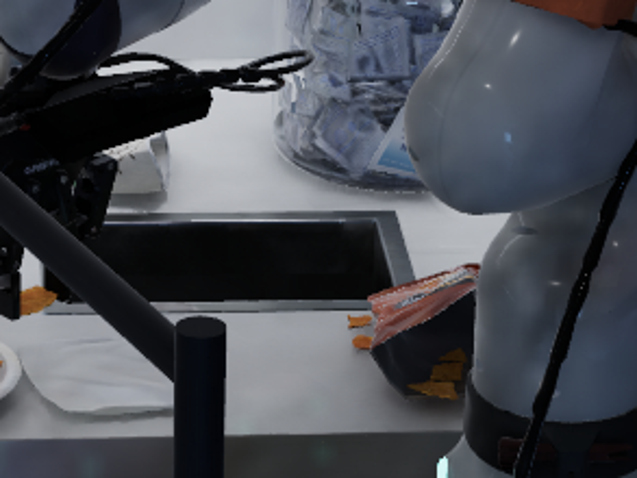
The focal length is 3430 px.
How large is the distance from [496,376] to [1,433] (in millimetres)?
437

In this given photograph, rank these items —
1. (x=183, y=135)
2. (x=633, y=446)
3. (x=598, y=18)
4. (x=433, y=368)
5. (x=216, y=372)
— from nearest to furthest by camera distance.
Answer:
(x=216, y=372)
(x=598, y=18)
(x=633, y=446)
(x=433, y=368)
(x=183, y=135)

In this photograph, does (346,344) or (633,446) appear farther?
(346,344)

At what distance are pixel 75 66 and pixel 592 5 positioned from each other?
1.215 feet

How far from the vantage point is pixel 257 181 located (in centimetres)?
282.8

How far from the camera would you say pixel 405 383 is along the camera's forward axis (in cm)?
248.1

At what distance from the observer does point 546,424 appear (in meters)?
2.107

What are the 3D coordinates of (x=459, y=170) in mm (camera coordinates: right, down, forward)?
(82, -40, 1993)

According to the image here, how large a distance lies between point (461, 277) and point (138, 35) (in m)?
0.375

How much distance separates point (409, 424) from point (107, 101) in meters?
0.337

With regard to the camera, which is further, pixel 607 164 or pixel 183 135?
pixel 183 135

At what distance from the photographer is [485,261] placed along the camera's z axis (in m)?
2.127

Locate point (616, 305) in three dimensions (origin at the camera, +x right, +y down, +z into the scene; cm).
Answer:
(18.1, 4.0, 208.6)

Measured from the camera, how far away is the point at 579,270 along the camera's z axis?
6.851ft

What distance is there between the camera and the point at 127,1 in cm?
216.7

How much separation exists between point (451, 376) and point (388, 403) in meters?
0.056

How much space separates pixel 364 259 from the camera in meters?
2.773

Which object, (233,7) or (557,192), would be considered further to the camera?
(233,7)

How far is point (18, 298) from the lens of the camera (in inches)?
93.84

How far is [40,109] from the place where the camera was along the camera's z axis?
225.5 cm

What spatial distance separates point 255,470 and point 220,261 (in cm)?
37.4

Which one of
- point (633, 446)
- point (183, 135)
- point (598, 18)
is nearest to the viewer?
point (598, 18)

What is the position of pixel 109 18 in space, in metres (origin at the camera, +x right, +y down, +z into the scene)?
(-0.131, -0.139, 2.152)
